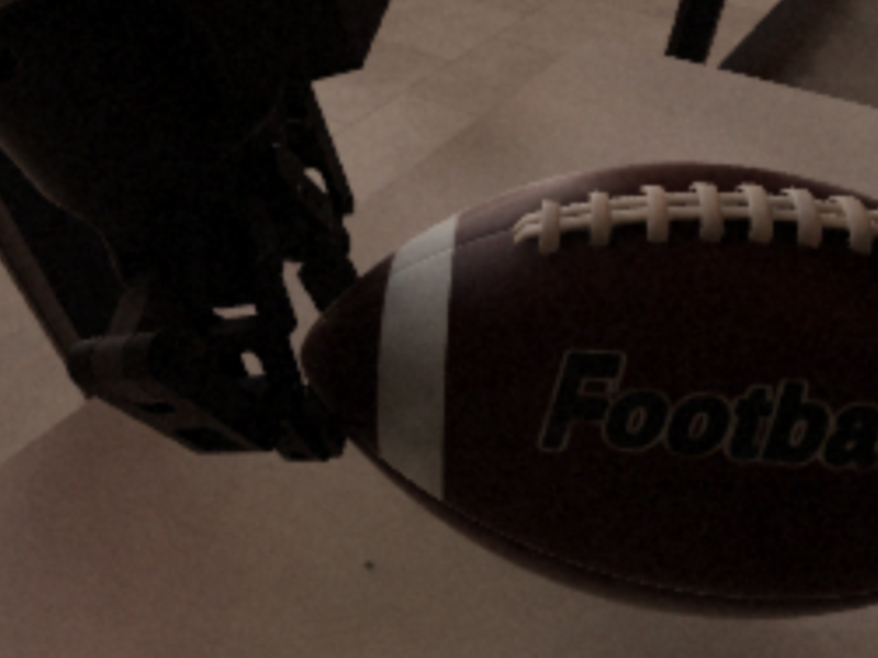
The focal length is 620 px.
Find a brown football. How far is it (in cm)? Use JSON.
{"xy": [841, 358], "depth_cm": 14.5}
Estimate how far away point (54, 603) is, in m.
0.278
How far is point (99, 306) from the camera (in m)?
0.428
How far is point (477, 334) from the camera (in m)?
0.171
